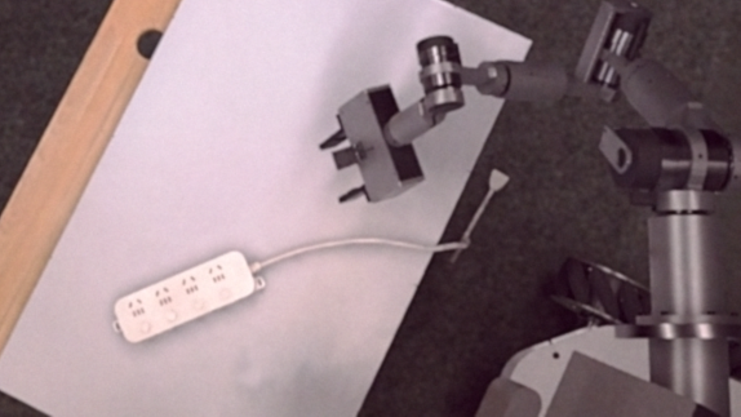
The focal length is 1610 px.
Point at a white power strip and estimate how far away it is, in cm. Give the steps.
Position in the image: (176, 293)
Edge pixels: (177, 275), (196, 318)
Span in pixels = √((196 − 177)² + (318 − 275)²) = 47 px
Physical span ≈ 6.8 cm
Distance from the camera = focal length × physical span ÷ span in pixels = 1610 × 6.8 ÷ 47 = 232.9 cm
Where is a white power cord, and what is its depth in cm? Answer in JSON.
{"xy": [493, 182], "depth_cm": 298.9}
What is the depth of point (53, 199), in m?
2.412
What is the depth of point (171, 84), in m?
2.419
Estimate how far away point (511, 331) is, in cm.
296.5
